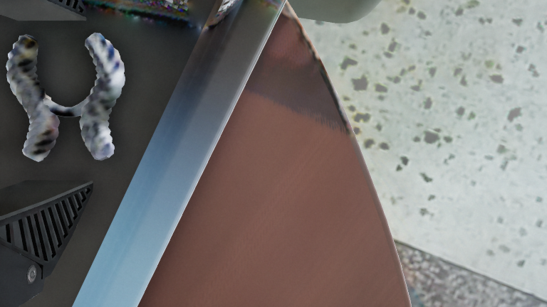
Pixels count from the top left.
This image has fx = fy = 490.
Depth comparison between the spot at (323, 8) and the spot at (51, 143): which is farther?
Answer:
The spot at (323, 8), I'd say.
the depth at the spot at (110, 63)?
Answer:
I'd estimate 0.198 metres.
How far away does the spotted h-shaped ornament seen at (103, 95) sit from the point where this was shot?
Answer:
Roughly 0.200 metres.
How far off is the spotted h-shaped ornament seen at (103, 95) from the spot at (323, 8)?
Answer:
The distance is about 0.557 metres.
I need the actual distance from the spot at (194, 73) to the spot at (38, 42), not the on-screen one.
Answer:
Straight line: 0.065 metres.
